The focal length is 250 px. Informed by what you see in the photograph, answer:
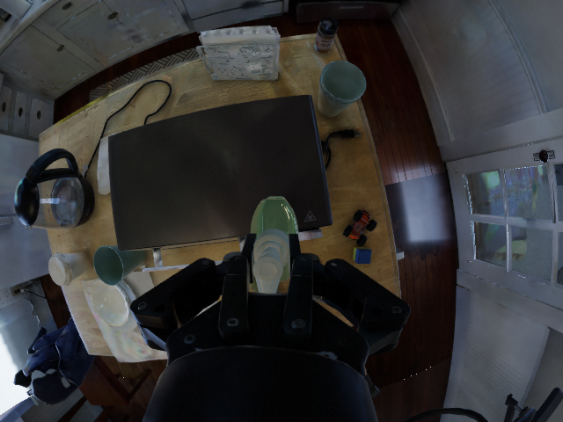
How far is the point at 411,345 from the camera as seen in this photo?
5.040ft

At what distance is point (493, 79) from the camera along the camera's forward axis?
81.2cm

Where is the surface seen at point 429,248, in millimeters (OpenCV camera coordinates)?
(1042, 263, 1505)

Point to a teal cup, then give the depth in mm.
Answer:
(109,265), 476 mm

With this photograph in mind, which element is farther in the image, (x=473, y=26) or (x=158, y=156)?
(x=473, y=26)

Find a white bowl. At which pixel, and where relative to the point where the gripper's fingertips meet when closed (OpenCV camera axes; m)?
(117, 308), offset (-0.451, 0.245, 0.355)

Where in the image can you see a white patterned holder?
(243, 56)

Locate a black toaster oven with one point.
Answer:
(254, 152)

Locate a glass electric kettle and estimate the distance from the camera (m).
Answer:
(44, 196), 0.364 m

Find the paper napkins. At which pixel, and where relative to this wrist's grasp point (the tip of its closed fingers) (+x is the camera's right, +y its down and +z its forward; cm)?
(262, 34), offset (-2.8, -35.0, 18.1)

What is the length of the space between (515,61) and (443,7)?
0.599 metres

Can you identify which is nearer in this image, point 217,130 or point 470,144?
point 217,130

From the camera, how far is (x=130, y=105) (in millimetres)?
540

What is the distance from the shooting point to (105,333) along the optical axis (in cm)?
55.9

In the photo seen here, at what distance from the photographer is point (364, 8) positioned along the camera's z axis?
1248 mm

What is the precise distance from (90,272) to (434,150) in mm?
1979

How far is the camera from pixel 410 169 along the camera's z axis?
147.9cm

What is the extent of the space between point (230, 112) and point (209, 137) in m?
0.050

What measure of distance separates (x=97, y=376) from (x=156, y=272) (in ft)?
4.450

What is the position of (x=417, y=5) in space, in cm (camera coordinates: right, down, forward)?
(92.8, -140.3, 108.3)

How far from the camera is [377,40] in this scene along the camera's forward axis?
1.435 metres

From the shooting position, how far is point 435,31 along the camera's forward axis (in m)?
1.058

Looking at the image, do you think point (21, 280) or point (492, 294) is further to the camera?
point (492, 294)
